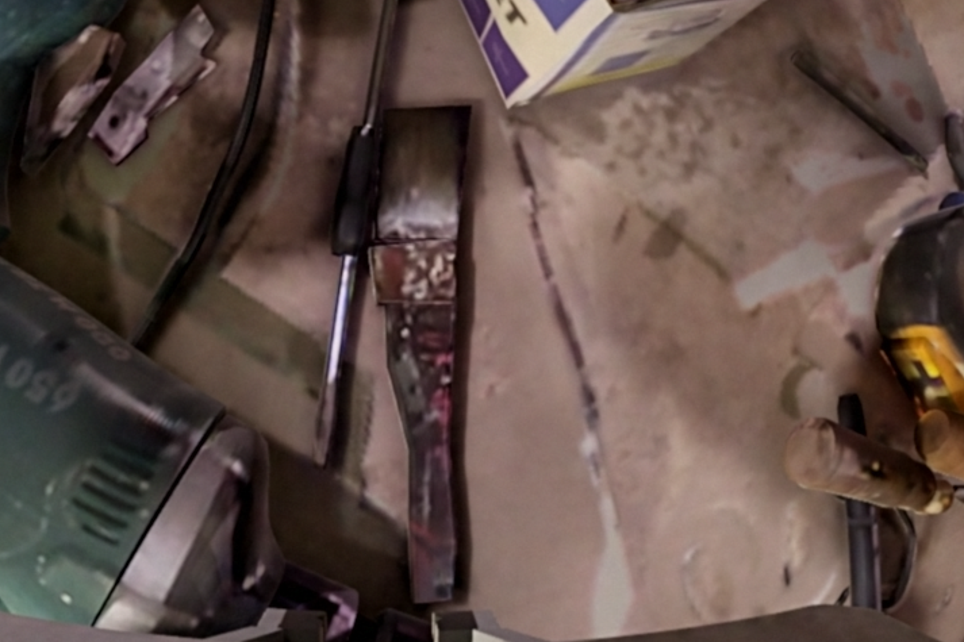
**Question:** Say the move that gets the fingers lined up with the screwdriver seen at [357, 168]. (Unit: cm)
**Answer:** 1.1 cm left / 15.2 cm up

**Question:** Must the end effector translate rightward to align with the paintbrush seen at [437, 160]?
**Answer:** Yes

**Question:** In the wrist cam, what up/down offset separates the end effector's pointing axis from the paintbrush seen at [437, 160], in cm?
**Answer:** 15.8 cm up

